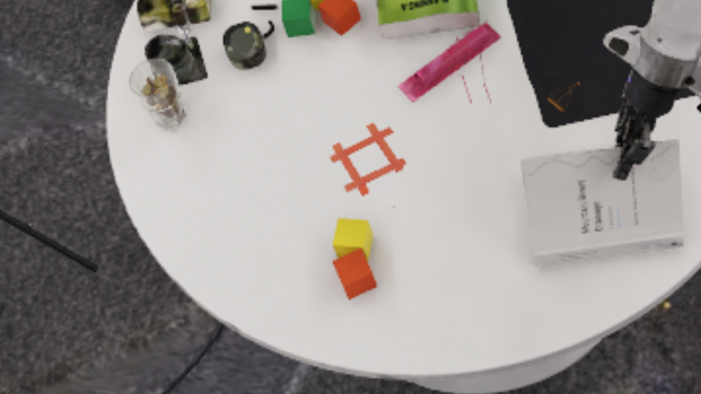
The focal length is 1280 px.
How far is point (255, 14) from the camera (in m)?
2.33
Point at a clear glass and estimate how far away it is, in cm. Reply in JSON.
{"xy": [173, 110], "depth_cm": 217.0}
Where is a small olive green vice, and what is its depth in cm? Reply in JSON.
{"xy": [155, 12], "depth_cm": 229.9}
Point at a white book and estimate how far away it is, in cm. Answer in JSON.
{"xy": [562, 230], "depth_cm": 197.3}
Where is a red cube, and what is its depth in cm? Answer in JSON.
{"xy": [341, 20], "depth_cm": 226.6}
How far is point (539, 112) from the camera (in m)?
2.18
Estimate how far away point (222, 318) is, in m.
2.02
